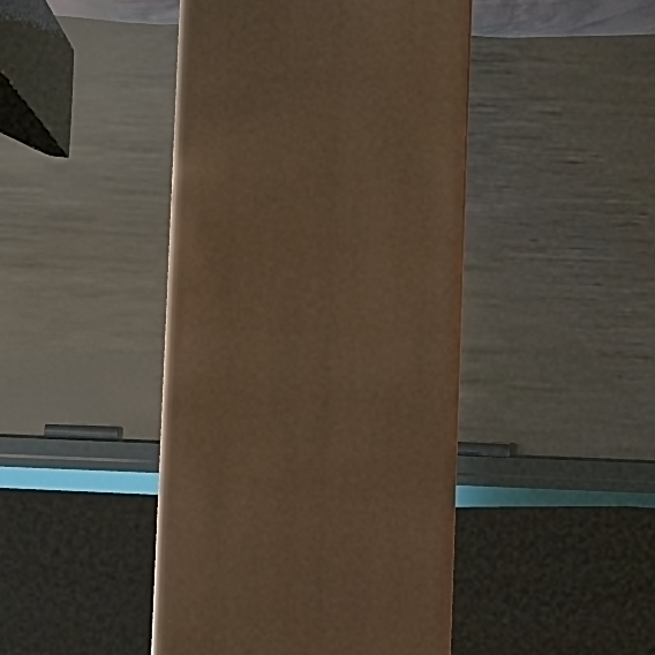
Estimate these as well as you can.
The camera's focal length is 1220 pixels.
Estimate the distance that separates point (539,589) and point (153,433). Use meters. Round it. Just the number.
0.7

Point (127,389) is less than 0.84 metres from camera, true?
No

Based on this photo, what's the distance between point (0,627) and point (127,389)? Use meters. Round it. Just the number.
0.4

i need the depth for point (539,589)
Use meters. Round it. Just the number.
2.0

